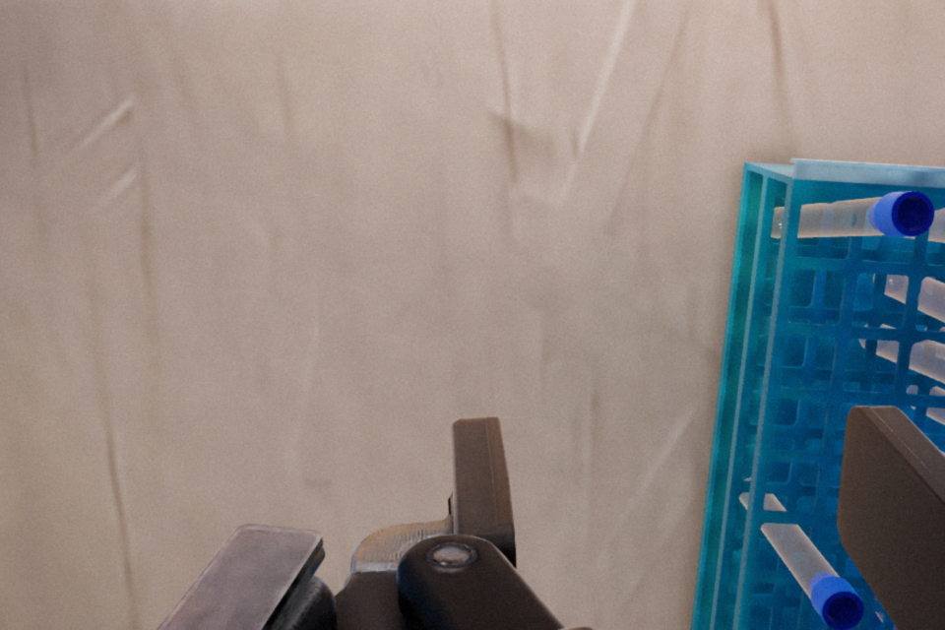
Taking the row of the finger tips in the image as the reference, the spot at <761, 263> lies above it.
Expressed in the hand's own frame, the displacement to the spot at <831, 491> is 114 millimeters to the right, 126 millimeters down and 235 millimeters forward.
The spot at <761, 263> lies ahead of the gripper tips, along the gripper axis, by 246 millimeters.
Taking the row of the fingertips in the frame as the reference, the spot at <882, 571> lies below it.
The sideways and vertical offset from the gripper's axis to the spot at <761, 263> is 83 millimeters to the right and 40 millimeters down.
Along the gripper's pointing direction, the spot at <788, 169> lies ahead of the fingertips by 257 millimeters.
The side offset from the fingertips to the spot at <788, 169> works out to 93 millimeters to the right.
